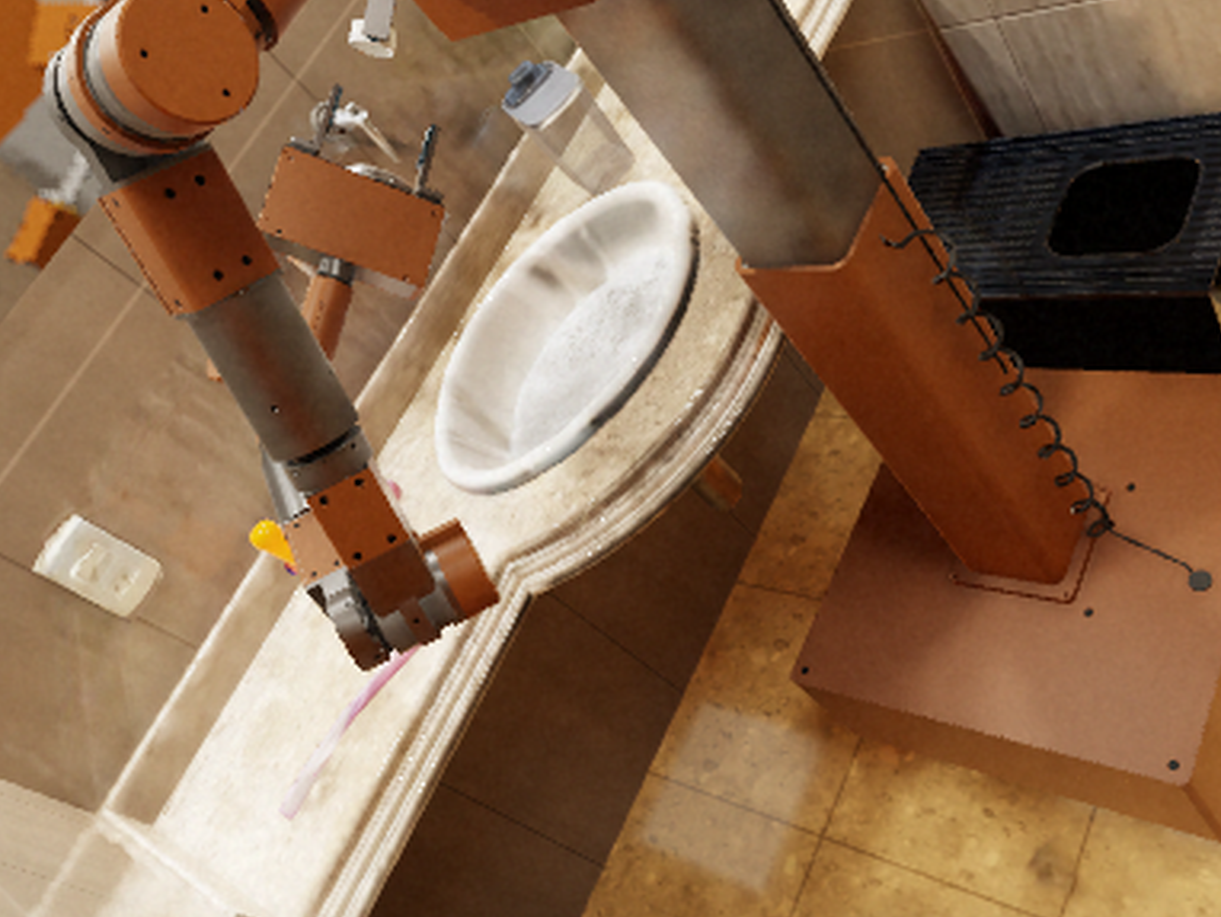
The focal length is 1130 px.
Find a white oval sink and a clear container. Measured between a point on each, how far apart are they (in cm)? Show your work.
White oval sink: pixel (535, 295), depth ≈ 158.5 cm
Clear container: pixel (580, 154), depth ≈ 152.9 cm
Offset in the image plane ≈ 19.3 cm
Depth offset = 158.5 − 152.9 = 5.6 cm
Straight-line distance = √(offset in the image plane² + depth offset²) = √(19.3² + 5.6²) = 20.1 cm
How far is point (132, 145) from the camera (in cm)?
63.9
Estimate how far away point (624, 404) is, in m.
1.297
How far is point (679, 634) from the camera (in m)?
2.036
